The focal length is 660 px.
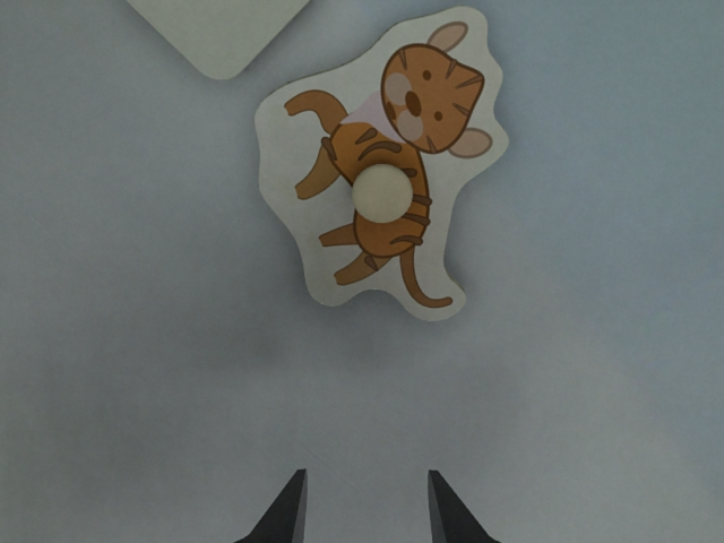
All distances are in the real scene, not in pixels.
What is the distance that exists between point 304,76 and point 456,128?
34mm

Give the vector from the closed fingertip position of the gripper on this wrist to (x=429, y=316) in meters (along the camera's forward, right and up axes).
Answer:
(0.025, 0.015, 0.032)

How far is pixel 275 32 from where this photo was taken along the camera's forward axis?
12.9cm

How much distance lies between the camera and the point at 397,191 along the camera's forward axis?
5.42 inches

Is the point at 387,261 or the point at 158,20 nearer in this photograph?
the point at 158,20

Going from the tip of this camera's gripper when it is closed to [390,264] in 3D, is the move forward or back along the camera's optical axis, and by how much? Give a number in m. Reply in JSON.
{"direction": "forward", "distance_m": 0.019}

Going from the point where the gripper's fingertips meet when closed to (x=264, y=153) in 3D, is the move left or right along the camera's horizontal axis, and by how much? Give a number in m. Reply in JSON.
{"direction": "left", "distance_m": 0.022}

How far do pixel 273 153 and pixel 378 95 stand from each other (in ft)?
0.085

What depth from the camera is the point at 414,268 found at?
15.5 cm

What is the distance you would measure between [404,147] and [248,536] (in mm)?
83

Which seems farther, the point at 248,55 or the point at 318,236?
the point at 318,236

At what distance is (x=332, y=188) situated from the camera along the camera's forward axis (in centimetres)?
14.6

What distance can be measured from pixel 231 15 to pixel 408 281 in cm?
7.0

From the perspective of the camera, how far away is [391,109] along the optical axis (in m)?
0.139

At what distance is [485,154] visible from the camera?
0.143 metres

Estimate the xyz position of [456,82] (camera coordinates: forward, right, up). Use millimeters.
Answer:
(136, 20, 39)

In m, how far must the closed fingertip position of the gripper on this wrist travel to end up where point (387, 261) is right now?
0.049

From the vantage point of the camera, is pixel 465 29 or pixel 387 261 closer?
pixel 465 29

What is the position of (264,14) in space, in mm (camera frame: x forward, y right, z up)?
(127, -19, 50)

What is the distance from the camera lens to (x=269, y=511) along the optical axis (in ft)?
0.373

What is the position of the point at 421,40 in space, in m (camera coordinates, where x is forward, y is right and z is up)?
(0.132, 0.012, 0.046)

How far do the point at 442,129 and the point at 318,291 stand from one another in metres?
0.048

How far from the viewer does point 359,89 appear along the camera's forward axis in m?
0.137

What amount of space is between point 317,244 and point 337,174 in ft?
0.058

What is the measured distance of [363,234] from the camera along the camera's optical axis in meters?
0.151
